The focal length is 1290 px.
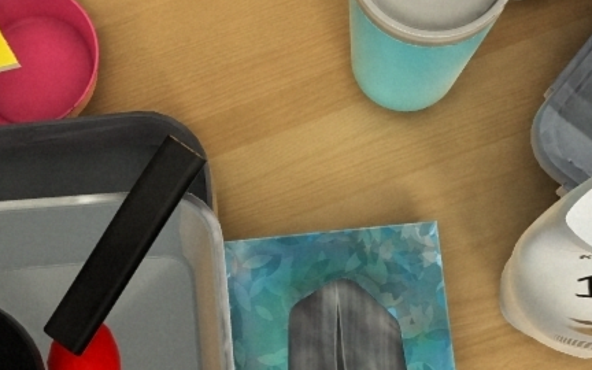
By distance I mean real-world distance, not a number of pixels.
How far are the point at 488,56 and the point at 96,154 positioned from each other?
252 millimetres

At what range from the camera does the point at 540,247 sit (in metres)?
0.554

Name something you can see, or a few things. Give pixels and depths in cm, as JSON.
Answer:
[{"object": "teal tumbler", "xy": [402, 13], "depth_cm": 62.3}]

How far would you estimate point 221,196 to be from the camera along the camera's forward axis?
0.795 m

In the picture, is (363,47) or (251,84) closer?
(363,47)

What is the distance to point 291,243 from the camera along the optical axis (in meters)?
0.732

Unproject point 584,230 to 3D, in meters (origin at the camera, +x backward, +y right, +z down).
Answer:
(-0.497, 0.109, 0.017)

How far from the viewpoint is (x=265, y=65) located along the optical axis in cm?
80.9

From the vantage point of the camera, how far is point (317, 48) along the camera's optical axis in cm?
81.0

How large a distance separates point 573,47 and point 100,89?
29.6 centimetres

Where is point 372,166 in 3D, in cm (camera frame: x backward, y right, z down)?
(-79.7, 4.7, -1.1)

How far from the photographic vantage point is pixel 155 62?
81.0cm

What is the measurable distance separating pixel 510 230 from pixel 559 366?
0.277 feet

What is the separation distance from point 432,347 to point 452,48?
178 millimetres

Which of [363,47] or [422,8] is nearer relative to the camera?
[422,8]

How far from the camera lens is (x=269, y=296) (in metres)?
0.727

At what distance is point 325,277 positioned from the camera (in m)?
0.728
